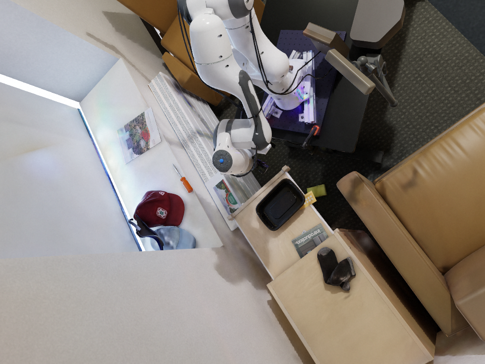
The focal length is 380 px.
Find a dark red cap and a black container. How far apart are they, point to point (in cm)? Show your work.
Dark red cap: pixel (170, 211), depth ≈ 188.0 cm
Black container: pixel (291, 197), depth ≈ 168.2 cm
Difference in the image plane ≈ 58.2 cm
Depth difference = 188.0 - 168.2 = 19.8 cm
Distance = sqrt(difference in the image plane^2 + depth difference^2) = sqrt(58.2^2 + 19.8^2) = 61.5 cm
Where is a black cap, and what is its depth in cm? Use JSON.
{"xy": [145, 230], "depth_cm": 184.4}
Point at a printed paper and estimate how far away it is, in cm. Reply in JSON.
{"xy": [132, 144], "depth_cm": 208.0}
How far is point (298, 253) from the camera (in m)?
1.636
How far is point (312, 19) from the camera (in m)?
1.699
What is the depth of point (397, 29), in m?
1.467
